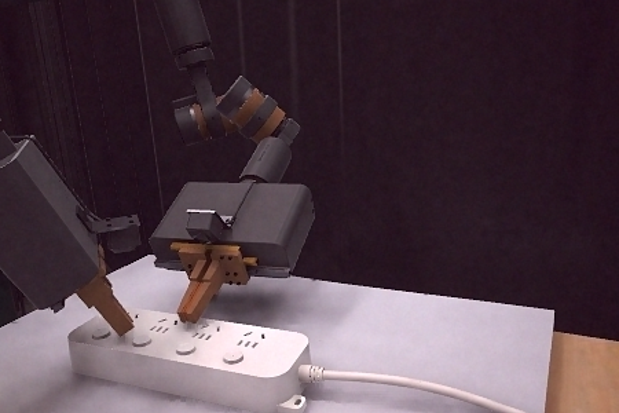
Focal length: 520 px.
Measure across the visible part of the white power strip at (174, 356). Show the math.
Actual size ≈ 21.3 cm
Endpoints: (67, 341), (323, 379)
Size in the image = √((323 - 67)² + (379 - 341)²) = 259 px
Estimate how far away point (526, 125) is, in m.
1.353
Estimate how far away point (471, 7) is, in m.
1.299
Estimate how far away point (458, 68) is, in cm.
135.4
